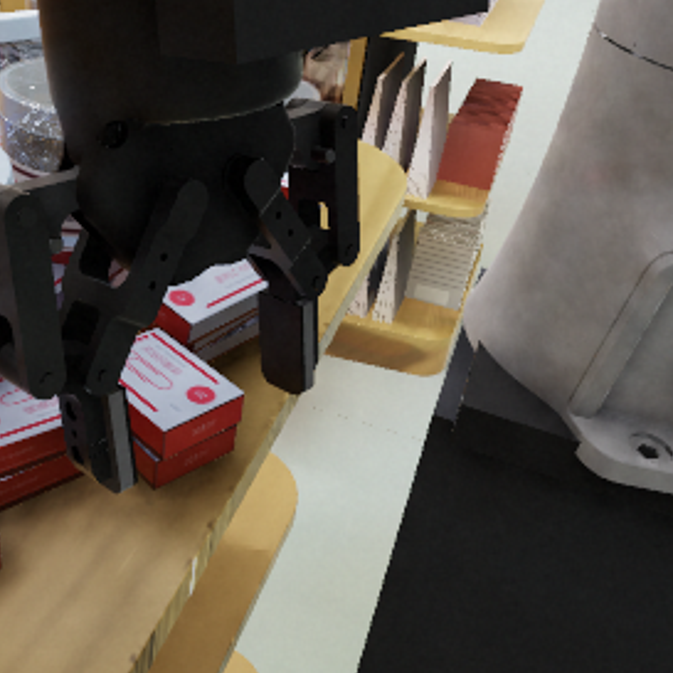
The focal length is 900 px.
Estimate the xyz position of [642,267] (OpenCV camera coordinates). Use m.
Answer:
(0.108, -0.025, 0.331)

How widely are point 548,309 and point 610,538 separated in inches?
4.12

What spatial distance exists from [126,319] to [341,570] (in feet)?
4.455

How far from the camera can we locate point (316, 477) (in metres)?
1.735

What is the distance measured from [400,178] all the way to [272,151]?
0.302 metres

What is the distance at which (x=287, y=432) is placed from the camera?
1.830 meters

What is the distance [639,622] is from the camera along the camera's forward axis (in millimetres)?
416

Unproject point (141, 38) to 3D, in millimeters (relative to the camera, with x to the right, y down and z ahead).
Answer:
(-49, -76, 221)

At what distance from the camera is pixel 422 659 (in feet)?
1.545

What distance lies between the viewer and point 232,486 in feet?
1.084

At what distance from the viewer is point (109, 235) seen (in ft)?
0.824

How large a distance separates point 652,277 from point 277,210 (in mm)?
138

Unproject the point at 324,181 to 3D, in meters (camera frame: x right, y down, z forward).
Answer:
(-0.005, -0.055, 0.316)

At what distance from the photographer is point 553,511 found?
398mm

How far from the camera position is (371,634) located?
18.62 inches

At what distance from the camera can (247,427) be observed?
358mm

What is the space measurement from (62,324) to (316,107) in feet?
0.377
